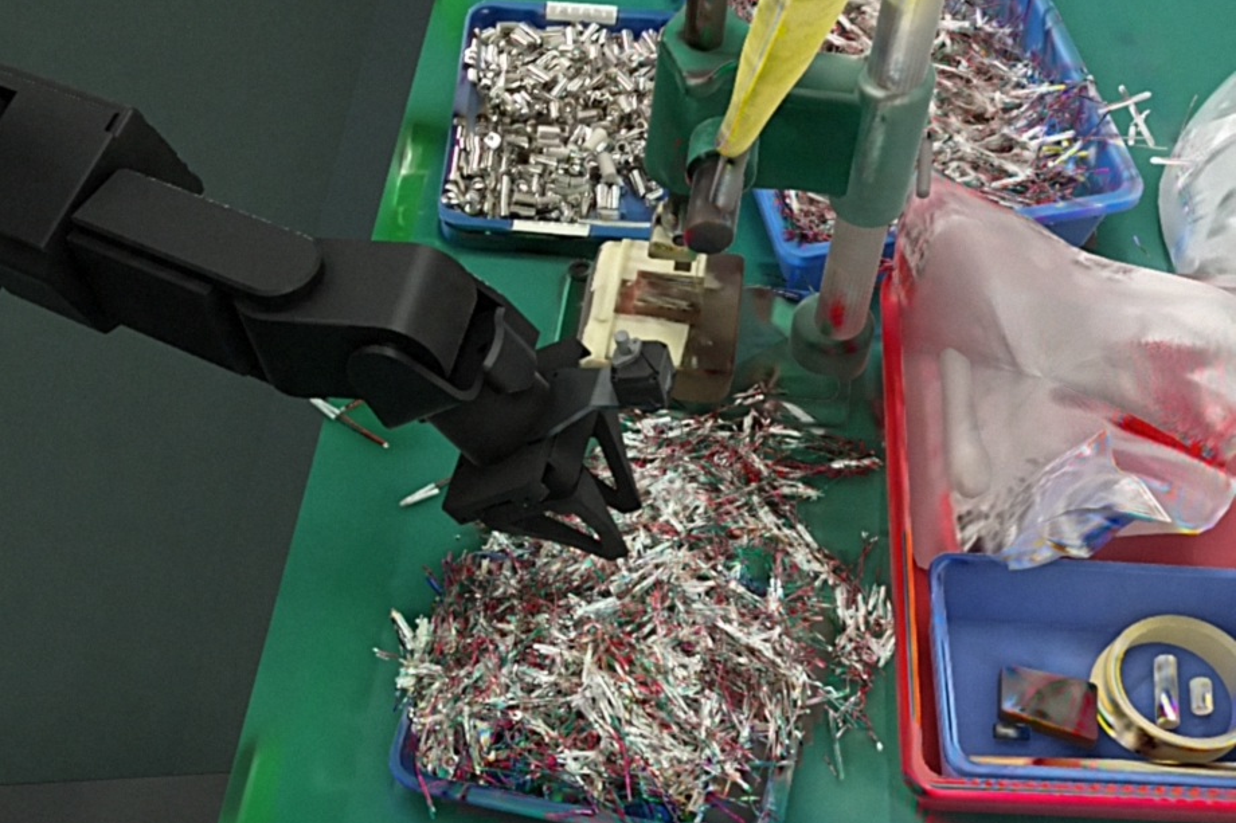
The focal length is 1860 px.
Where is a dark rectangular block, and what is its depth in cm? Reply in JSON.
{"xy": [1019, 694], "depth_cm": 106.3}
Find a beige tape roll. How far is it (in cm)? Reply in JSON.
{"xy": [1113, 698], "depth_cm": 105.6}
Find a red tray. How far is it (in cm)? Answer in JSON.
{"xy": [1213, 803], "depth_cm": 98.0}
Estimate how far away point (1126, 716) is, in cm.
105.0
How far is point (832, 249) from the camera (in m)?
1.104
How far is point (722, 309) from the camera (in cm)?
117.8
